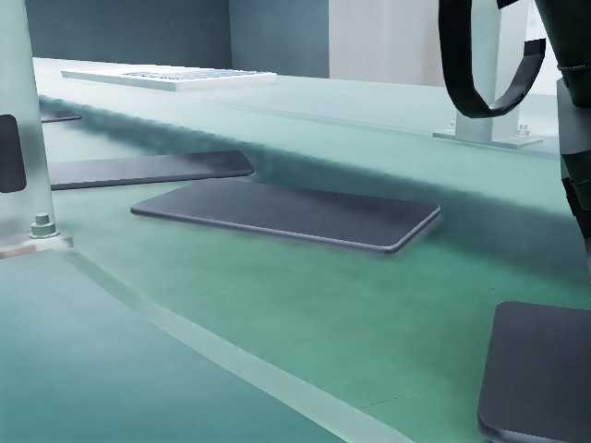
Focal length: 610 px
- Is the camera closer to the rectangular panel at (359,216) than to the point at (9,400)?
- No
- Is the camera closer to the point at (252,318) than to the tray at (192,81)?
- Yes
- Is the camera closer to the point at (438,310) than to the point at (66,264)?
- Yes
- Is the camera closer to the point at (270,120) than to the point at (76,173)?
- No
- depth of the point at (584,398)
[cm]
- 17 centimeters
